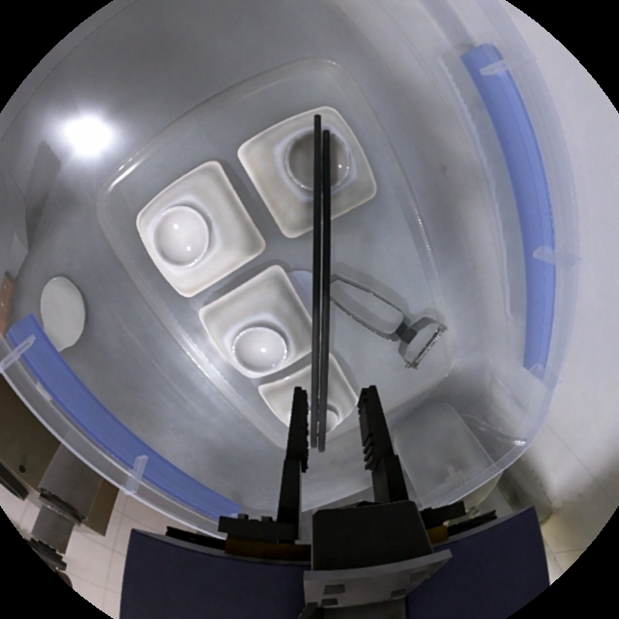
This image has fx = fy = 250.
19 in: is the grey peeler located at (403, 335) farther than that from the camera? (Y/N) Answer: N.
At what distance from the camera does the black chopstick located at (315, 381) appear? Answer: 7.3 in.
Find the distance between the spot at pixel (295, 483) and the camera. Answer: 3.0 in.
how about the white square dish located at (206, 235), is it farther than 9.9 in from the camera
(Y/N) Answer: N.
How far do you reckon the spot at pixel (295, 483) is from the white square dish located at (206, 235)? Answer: 5.4 in.
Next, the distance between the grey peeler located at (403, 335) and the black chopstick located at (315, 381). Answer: 3.7 in.
